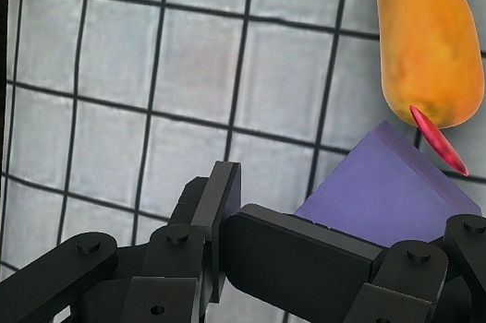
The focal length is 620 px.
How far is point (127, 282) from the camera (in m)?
0.131
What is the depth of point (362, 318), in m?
0.104
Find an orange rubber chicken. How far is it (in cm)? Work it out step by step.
Position in the image: (442, 24)
Endpoints: (381, 85), (483, 79)
Span in the image = √((483 − 381)² + (85 − 79)²) = 102 px
Physical span ≈ 3.2 cm
Distance from the camera = focal length × physical span ÷ span in the image = 620 × 3.2 ÷ 102 = 19.5 cm
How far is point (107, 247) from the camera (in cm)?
13.2
